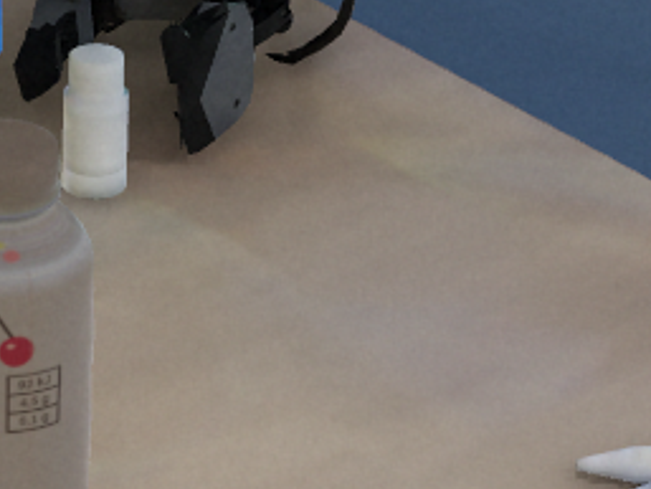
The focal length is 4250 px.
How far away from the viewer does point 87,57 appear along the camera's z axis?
169.5 cm

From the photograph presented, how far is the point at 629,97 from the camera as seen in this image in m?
3.45

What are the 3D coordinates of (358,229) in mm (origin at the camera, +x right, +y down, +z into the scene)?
(13, -6, 1705)

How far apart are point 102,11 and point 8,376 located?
0.43 m

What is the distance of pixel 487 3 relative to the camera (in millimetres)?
3596

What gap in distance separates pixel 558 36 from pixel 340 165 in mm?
1810

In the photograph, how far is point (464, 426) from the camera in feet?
5.17

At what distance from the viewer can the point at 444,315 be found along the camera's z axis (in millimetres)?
1648

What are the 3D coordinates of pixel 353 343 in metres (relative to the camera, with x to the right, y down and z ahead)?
(0.011, 0.038, 1.626)

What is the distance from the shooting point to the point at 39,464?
54.57 inches

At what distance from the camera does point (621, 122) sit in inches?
134.40

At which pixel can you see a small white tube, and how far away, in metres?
[102,143], 1.703 metres

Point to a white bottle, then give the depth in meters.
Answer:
[13,252], 1.354 meters

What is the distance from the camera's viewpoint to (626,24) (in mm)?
3574
